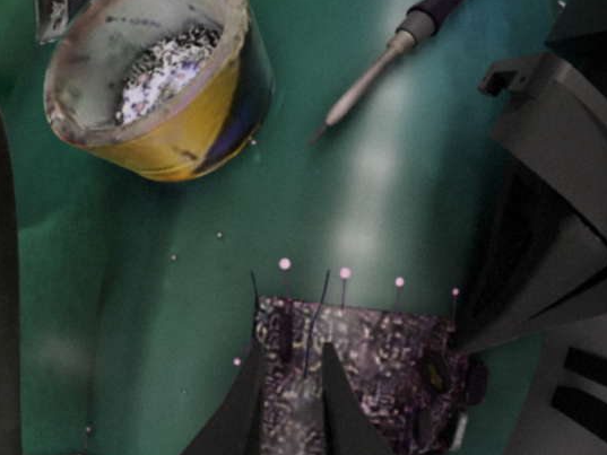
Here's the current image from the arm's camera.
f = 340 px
Is the TCP nearer the round hollow cup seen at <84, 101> or point <253, 106>?
a) the round hollow cup
b) point <253, 106>
b) point <253, 106>
What's the forward offset of the soldering iron from the fingertips along the tool axis?
a) 2.3 cm
b) 1.1 cm
c) 4.8 cm
d) 10.2 cm
d) 10.2 cm
Test item: indicate whether the soldering iron is located left or right of the gripper.
a) right
b) left
a) right
Is point <451, 207> left or right of the robot hand?
a) left
b) right
b) right
i need the depth for point <451, 207>
a) 14.3 cm
b) 6.7 cm
a) 14.3 cm
